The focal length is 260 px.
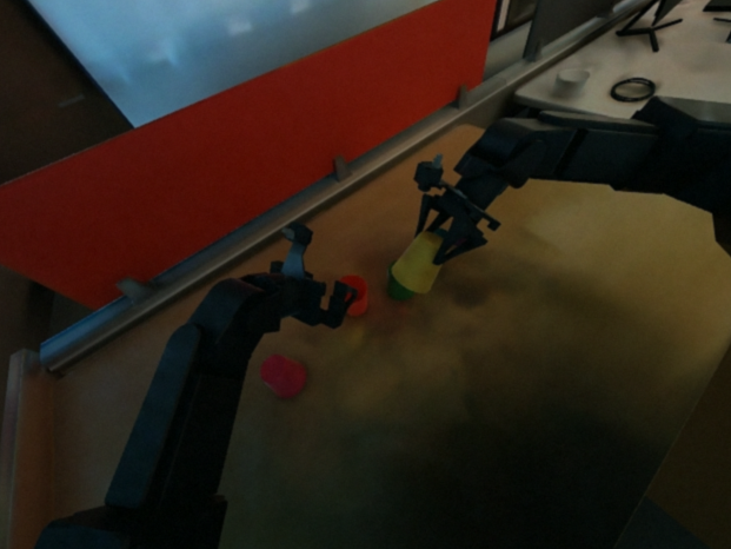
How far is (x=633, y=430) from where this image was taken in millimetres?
438

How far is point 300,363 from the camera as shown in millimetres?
581

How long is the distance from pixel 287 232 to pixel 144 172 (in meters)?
0.46

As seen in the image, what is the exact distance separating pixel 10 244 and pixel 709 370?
4.296 ft

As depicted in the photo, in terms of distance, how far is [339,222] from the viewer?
830 millimetres

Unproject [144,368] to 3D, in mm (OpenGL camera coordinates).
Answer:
(-537, -227, -631)

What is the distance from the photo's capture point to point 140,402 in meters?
0.58

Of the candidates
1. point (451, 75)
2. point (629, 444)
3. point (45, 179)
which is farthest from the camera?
point (451, 75)

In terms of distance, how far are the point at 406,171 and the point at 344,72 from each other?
1.173 ft

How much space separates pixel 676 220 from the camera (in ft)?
2.15

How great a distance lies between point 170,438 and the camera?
22.3 cm

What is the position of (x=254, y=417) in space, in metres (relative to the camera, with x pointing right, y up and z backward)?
(-0.226, -0.291, -0.532)

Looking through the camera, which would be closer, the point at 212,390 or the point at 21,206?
the point at 212,390

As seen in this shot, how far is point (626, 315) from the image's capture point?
1.785 ft

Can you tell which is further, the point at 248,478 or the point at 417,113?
the point at 417,113

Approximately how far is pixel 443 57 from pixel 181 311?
1.14m

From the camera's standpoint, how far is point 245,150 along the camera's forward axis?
25.76 inches
